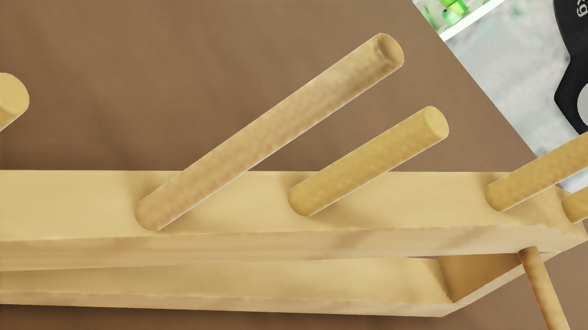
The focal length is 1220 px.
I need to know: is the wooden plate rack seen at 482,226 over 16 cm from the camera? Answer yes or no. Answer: yes
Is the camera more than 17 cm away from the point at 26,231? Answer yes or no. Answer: yes
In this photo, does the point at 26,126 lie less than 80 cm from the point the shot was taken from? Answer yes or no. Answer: yes
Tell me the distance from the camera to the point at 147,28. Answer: The point at 147,28 sits about 41.5 cm away.
